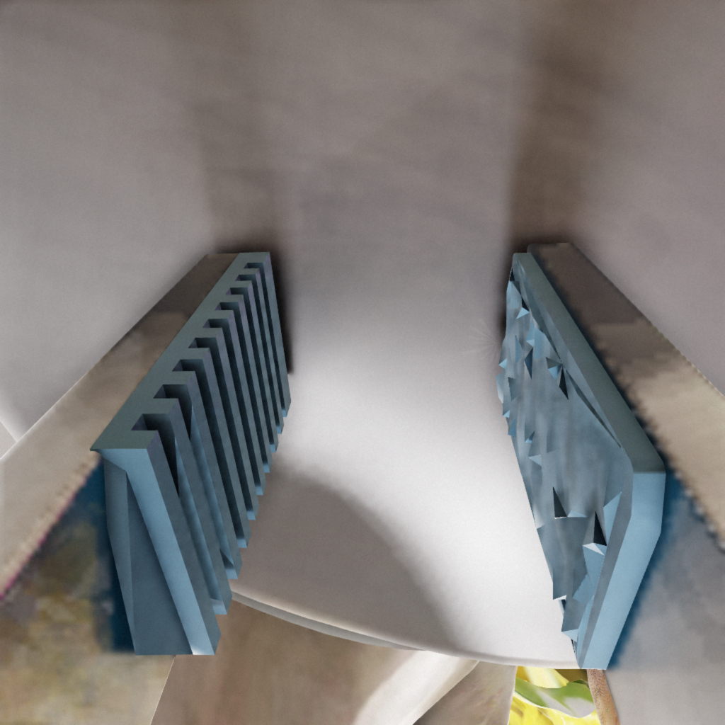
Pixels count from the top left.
Should the TCP slide left or right to align with the spot at pixel (682, 274)?
Measured against the claw, the spot at pixel (682, 274) lies right.

Are my fingertips within 60 mm of the spot at pixel (418, 115)?
Yes.

In the wrist view, how should the gripper be shifted to sit in line with the spot at pixel (544, 20)? Use mm.
The horizontal and vertical correction to target the spot at pixel (544, 20) is 18 mm right and 37 mm up.

From the hand camera, give the spot at pixel (682, 274)'s vertical offset from the gripper centerline. Use mm.
For the arm to point straight at the spot at pixel (682, 274), its up/down shift in the gripper's own frame is 7 mm up.

How far must the end effector move forward until its tips are level with the spot at pixel (544, 20)? Use mm.
The axial distance from the jaws to the spot at pixel (544, 20) is 10 mm.

